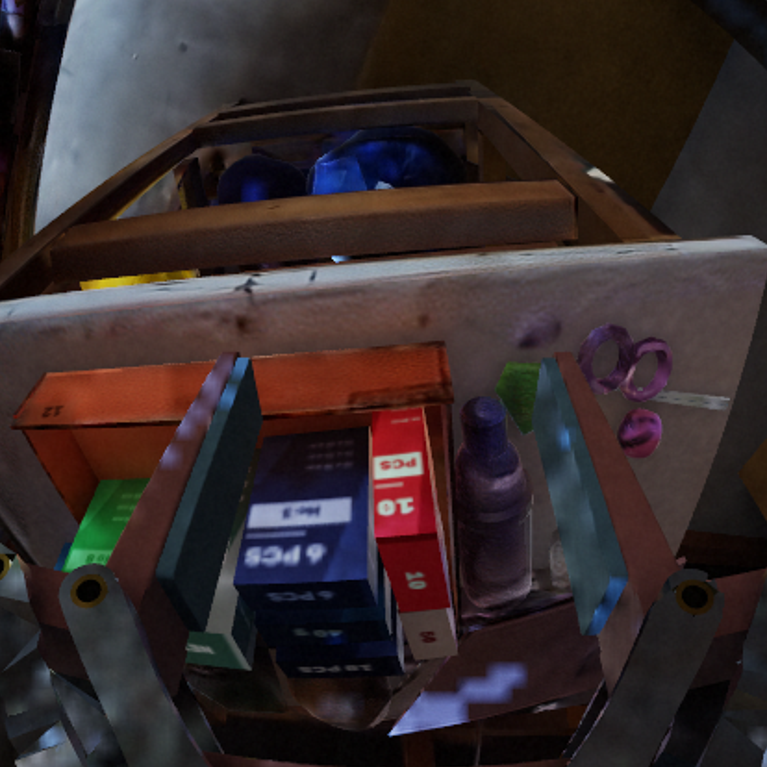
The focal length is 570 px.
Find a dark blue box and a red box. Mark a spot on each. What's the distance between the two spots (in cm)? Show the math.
Dark blue box: pixel (314, 486), depth ≈ 23.7 cm
Red box: pixel (406, 517), depth ≈ 18.7 cm
Gap in the image plane ≈ 4.1 cm
Depth gap = 23.7 - 18.7 = 5.0 cm
Distance = √(gap in the image plane² + depth gap²) = √(4.1² + 5.0²) = 6.5 cm
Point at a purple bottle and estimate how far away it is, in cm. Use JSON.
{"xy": [502, 512], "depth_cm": 26.3}
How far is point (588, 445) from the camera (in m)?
0.099
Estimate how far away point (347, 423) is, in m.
0.268
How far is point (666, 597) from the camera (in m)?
0.064
